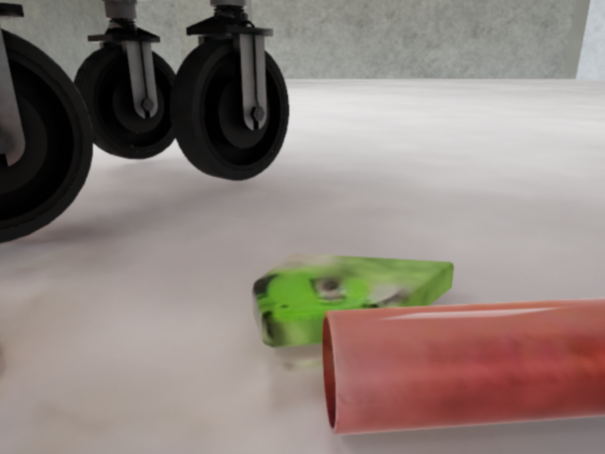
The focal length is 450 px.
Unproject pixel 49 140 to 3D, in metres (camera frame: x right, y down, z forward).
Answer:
(-0.250, -0.086, 0.447)

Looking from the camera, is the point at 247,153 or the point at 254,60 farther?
the point at 247,153

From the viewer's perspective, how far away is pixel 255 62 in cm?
57.2

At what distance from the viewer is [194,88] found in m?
0.535

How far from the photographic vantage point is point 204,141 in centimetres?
56.2

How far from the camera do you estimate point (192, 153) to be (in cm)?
57.2

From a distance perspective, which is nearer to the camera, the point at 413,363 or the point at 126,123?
the point at 413,363

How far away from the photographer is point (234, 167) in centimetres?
61.2

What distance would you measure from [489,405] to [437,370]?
2.7cm

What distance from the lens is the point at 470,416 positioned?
18.4 centimetres

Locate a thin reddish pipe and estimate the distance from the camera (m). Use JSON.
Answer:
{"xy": [538, 371], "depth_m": 0.181}

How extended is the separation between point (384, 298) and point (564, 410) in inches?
4.27

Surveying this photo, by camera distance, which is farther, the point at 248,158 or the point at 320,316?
the point at 248,158

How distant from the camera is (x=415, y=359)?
18.0 cm

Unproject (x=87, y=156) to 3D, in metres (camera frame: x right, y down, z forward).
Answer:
(-0.216, -0.071, 0.452)

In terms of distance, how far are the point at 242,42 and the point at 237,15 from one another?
40mm

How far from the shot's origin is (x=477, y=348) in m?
0.182

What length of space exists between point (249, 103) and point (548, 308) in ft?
1.540
